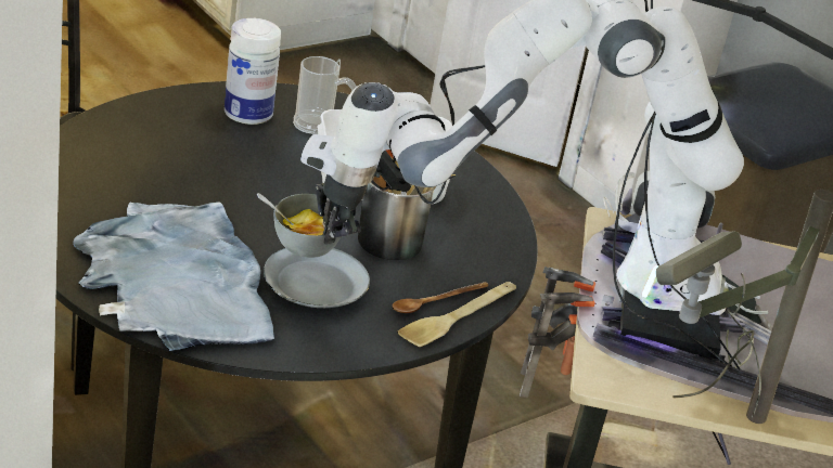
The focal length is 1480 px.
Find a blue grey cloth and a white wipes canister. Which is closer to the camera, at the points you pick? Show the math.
Blue grey cloth: pixel (204, 287), depth ≈ 273.9 cm
White wipes canister: pixel (243, 70), depth ≈ 320.6 cm
Depths: 273.9 < 320.6
Closer to the camera: blue grey cloth
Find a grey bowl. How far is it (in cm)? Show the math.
Location: (293, 241)
Opposite edges: (275, 228), (330, 250)
Size in pixels = √((330 - 275)² + (250 - 228)²) = 59 px
Actual size ≈ 11.0 cm
Depth = focal length · actual size / size in pixels = 1480 · 11.0 / 59 = 275.9 cm
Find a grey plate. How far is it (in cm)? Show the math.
Location: (351, 281)
Opposite edges: (264, 277), (369, 277)
Size in pixels = 369 - 264 = 105 px
Actual size ≈ 20.2 cm
Depth = focal length · actual size / size in pixels = 1480 · 20.2 / 105 = 284.7 cm
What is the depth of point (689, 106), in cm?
265.4
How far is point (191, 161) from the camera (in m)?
3.114
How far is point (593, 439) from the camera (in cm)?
314.4
